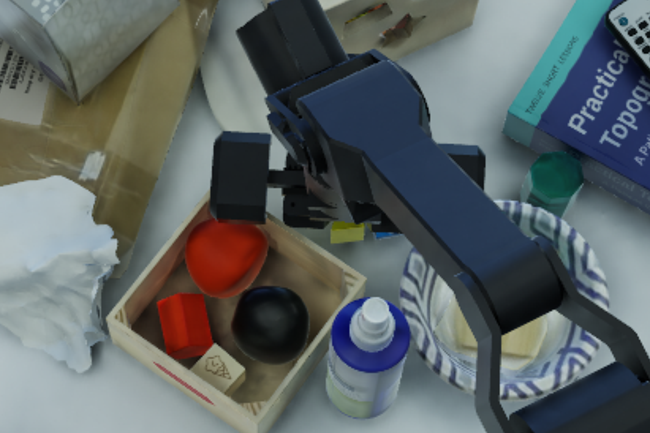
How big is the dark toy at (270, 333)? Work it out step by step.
Actual size ≈ 5.8 cm
Edges: (270, 286), (270, 365)
Size in pixels = 365 - 286 = 79 px
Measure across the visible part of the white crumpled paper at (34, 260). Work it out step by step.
Actual size ≈ 11.7 cm
Edges: (2, 325), (74, 181)
Size in pixels = √((74 - 2)² + (325 - 181)²) = 161 px
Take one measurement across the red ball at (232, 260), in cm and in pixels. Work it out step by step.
Actual size ≈ 5.7 cm
Edges: (185, 253), (262, 265)
Size in pixels = √((262 - 185)² + (265 - 253)²) = 78 px
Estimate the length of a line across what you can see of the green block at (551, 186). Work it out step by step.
Actual size ≈ 4.4 cm
Edges: (542, 208), (566, 152)
Size in pixels = √((566 - 542)² + (208 - 152)²) = 61 px
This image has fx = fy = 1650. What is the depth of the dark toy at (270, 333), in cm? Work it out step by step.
Distance from the camera = focal length × actual size / size in pixels = 1650 × 5.8 / 79 = 121.1 cm
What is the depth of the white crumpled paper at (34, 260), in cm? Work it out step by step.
Distance from the camera = focal length × actual size / size in pixels = 1650 × 11.7 / 161 = 119.9 cm
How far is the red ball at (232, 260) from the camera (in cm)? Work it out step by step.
Distance from the camera = focal length × actual size / size in pixels = 1650 × 5.7 / 78 = 120.6 cm
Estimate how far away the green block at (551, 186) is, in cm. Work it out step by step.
Distance from the camera = focal length × actual size / size in pixels = 1650 × 4.4 / 61 = 119.0 cm
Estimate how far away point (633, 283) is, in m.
1.236
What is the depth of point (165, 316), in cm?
118.9
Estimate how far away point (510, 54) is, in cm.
129.8
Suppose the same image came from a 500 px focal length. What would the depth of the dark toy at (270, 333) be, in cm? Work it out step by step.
Distance from the camera = focal length × actual size / size in pixels = 500 × 5.8 / 79 = 36.7 cm
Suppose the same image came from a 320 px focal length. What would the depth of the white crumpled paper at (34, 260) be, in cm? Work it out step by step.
Distance from the camera = focal length × actual size / size in pixels = 320 × 11.7 / 161 = 23.3 cm
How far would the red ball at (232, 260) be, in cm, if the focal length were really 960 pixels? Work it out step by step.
Distance from the camera = focal length × actual size / size in pixels = 960 × 5.7 / 78 = 70.2 cm
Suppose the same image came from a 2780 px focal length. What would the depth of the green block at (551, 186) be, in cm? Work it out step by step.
Distance from the camera = focal length × actual size / size in pixels = 2780 × 4.4 / 61 = 200.5 cm
